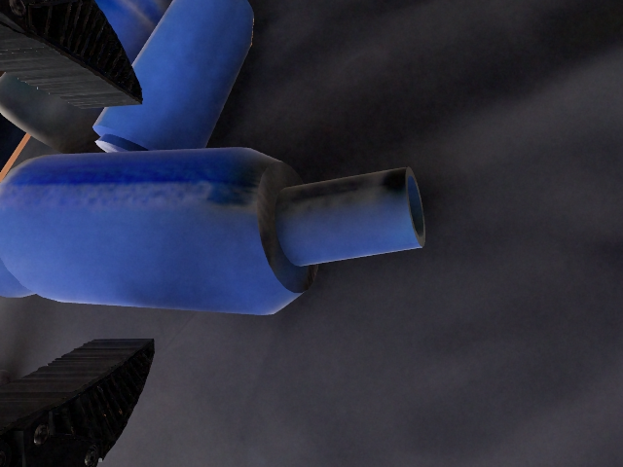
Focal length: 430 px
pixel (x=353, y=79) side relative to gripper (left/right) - right
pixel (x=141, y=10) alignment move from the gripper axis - 1.6 centimetres to the left / 11.1 centimetres up
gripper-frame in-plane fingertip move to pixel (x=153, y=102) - 0.3 centimetres to the left / 5.8 centimetres up
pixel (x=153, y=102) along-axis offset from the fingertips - 2.3 centimetres
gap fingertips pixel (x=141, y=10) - 11.9 centimetres
